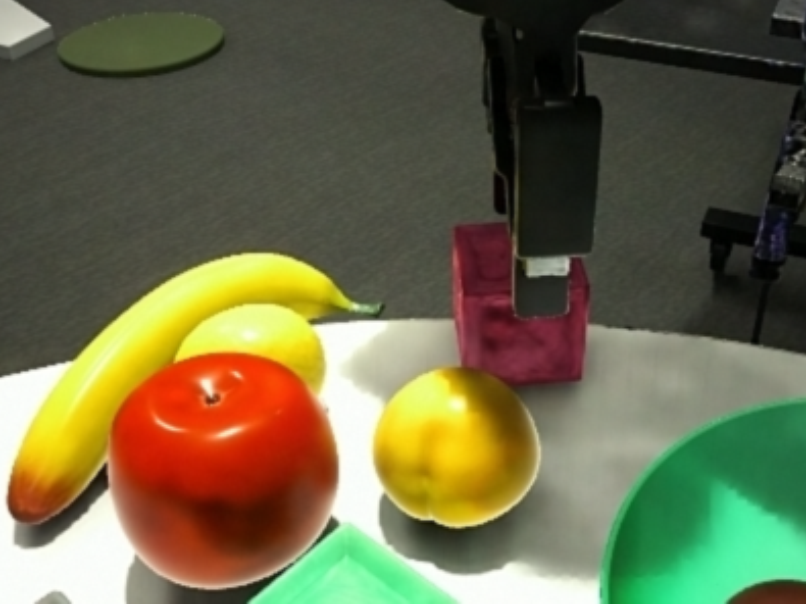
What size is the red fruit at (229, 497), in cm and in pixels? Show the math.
True span ≈ 7.7 cm
Edges: (194, 355), (251, 581)
Apparent span = √((251 − 194)² + (581 − 355)²) = 233 px
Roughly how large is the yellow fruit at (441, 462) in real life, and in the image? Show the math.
True span ≈ 5.8 cm
Edges: (398, 506), (513, 391)
Apparent span = √((513 − 398)² + (506 − 391)²) = 163 px
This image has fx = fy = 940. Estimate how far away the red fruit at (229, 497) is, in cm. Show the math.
Distance from the camera = focal length × true span / apparent span = 940 × 7.7 / 233 = 31.1 cm
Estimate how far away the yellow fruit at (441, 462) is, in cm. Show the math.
Distance from the camera = focal length × true span / apparent span = 940 × 5.8 / 163 = 33.4 cm
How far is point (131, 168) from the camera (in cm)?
212.4
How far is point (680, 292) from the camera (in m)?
1.758
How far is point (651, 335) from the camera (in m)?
0.449
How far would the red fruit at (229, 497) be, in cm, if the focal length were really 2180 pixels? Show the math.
Distance from the camera = focal length × true span / apparent span = 2180 × 7.7 / 233 = 72.0 cm
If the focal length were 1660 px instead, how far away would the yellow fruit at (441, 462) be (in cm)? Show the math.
Distance from the camera = focal length × true span / apparent span = 1660 × 5.8 / 163 = 59.1 cm
